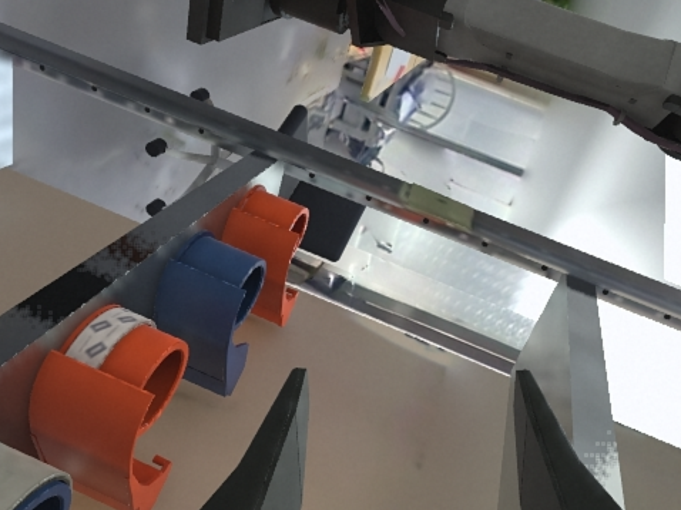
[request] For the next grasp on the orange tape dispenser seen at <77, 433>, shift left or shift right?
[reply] Left.
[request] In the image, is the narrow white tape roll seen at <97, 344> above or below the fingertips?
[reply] Above.
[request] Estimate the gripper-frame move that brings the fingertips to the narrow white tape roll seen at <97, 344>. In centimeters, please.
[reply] Left by 21.5 cm, down by 13.7 cm, forward by 22.3 cm.
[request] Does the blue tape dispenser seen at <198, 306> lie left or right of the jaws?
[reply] Left.
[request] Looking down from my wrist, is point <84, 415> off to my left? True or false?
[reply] True.
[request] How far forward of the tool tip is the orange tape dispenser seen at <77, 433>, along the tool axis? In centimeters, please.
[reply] 18.8 cm.
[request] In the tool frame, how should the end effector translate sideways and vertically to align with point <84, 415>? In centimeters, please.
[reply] Left by 21.1 cm, down by 16.7 cm.
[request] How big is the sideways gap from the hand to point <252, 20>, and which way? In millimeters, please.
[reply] Left by 125 mm.
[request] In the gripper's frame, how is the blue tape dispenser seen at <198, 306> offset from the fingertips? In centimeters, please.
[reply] Left by 18.2 cm, down by 16.6 cm, forward by 31.6 cm.
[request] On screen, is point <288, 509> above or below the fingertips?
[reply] Below.
